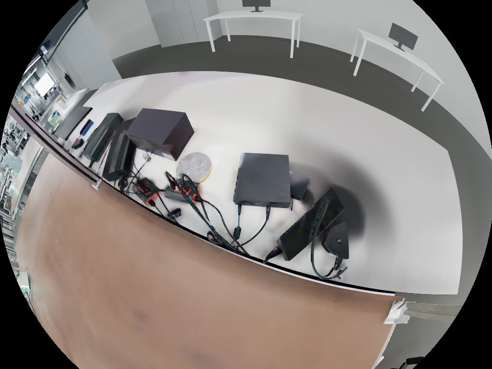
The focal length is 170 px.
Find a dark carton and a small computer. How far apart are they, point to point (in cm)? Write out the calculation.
Dark carton: pixel (168, 129), depth ≈ 46.1 cm
Small computer: pixel (260, 186), depth ≈ 42.6 cm
Offset across the image ≈ 31.8 cm
Depth offset = 46.1 - 42.6 = 3.5 cm
Total distance = √(offset across the image² + depth offset²) = √(31.8² + 3.5²) = 32.0 cm
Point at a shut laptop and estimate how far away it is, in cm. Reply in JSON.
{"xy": [72, 121], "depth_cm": 83.7}
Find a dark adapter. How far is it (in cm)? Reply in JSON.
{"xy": [335, 237], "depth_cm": 36.3}
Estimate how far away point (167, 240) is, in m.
0.421
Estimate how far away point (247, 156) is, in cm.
46.9
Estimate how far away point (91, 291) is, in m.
0.343
